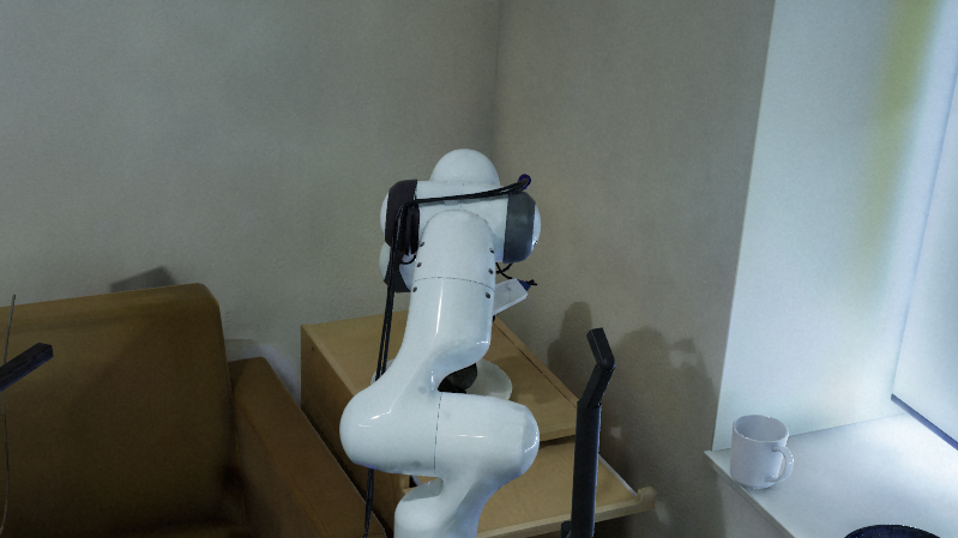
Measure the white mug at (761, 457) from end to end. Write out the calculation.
Actual span ≈ 12.5 cm
Opposite edges: (761, 414), (761, 487)
Apparent span = 487 - 414 = 73 px
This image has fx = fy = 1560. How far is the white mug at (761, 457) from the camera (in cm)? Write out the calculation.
Distance from the camera = focal length × actual span / apparent span = 1560 × 12.5 / 73 = 267.1 cm
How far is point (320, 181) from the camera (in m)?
3.22
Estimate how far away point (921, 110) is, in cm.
256.8
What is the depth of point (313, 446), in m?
2.80
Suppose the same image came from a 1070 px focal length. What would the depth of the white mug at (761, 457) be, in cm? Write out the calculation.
Distance from the camera = focal length × actual span / apparent span = 1070 × 12.5 / 73 = 183.2 cm
